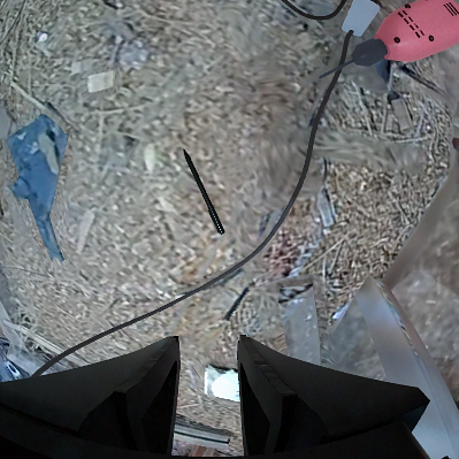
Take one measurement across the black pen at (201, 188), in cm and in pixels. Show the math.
Actual size: about 13.5 cm
Endpoints: (183, 148), (222, 234)
Size in pixels = sqrt((222 - 183)^2 + (234 - 148)^2) = 94 px
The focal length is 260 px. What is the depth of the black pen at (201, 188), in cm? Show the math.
Distance = focal length * actual size / size in pixels = 260 * 13.5 / 94 = 37.3 cm
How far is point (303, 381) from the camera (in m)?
0.044
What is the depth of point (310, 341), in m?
0.346
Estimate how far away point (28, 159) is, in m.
0.430
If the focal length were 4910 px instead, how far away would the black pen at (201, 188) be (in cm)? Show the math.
Distance = focal length * actual size / size in pixels = 4910 * 13.5 / 94 = 705.2 cm
